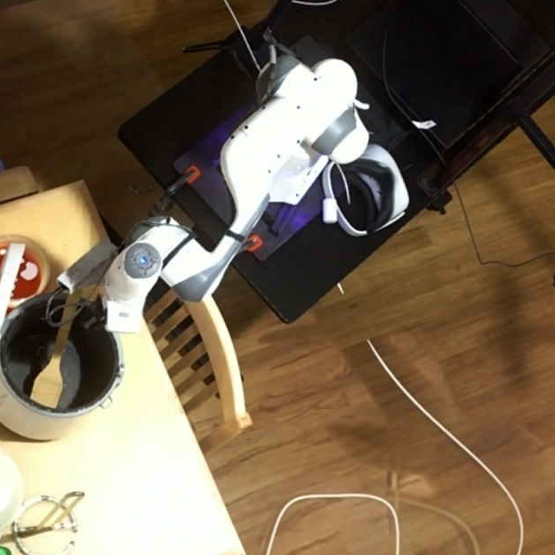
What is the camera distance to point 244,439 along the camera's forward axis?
4658 mm

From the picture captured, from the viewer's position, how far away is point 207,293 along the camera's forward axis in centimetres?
332.7

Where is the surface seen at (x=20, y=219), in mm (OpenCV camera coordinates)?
(-557, -126, 3816)

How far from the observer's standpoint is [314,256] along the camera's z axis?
406.4 centimetres

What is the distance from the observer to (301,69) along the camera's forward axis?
133.57 inches

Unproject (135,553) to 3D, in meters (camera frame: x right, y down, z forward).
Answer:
(-0.293, 0.571, 3.647)

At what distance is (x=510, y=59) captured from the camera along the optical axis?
4051mm

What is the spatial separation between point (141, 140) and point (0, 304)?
89.1cm

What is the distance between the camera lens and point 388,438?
479.8 cm

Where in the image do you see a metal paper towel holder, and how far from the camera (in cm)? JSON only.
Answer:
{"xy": [24, 505], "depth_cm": 359.4}

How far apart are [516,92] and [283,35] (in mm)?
617

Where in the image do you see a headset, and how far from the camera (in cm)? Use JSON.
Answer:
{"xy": [368, 177], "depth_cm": 410.8}

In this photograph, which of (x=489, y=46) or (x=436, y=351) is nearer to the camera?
(x=489, y=46)

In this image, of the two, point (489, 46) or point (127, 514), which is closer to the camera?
point (127, 514)

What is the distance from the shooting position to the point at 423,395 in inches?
192.05

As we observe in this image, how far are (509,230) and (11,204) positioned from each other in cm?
182.9

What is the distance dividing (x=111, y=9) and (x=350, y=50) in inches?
40.50

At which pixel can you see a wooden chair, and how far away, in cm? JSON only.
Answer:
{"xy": [199, 312], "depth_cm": 380.6}

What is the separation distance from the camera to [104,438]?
12.172ft
